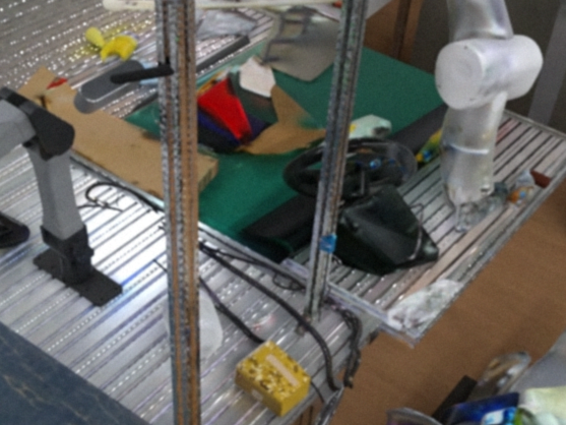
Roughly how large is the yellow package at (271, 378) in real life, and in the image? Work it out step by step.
Real size ≈ 12.3 cm
Opposite edges: (248, 355), (296, 404)
Size in pixels = sqrt((296 - 248)^2 + (404 - 355)^2) = 69 px
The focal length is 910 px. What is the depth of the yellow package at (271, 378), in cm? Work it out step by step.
Distance = focal length * real size / size in pixels = 910 * 12.3 / 69 = 162.2 cm
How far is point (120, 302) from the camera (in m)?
1.82
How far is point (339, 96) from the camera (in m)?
1.46
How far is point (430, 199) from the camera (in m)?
2.20
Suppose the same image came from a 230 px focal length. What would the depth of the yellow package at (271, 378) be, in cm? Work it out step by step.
Distance = focal length * real size / size in pixels = 230 * 12.3 / 69 = 41.0 cm
